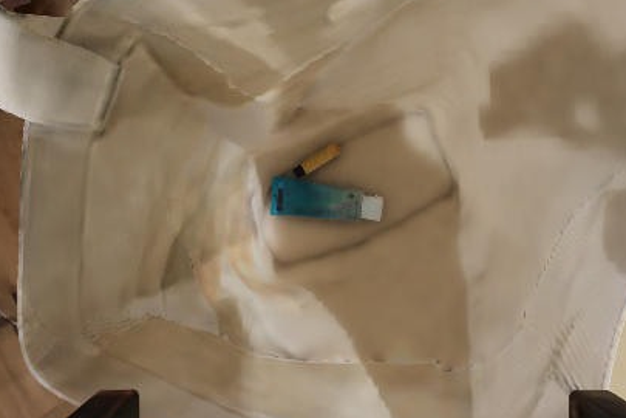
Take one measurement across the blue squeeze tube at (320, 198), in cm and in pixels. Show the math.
True size ≈ 12.0 cm
Endpoints: (272, 195), (361, 202)
Apparent size = √((361 - 272)² + (202 - 195)²) = 89 px
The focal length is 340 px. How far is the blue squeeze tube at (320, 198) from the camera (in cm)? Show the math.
Distance = focal length × true size / apparent size = 340 × 12.0 / 89 = 45.8 cm
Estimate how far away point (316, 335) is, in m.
0.282
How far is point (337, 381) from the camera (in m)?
0.235
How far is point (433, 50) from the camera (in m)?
0.253
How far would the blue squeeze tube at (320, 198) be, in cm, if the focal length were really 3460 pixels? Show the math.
Distance = focal length × true size / apparent size = 3460 × 12.0 / 89 = 466.5 cm
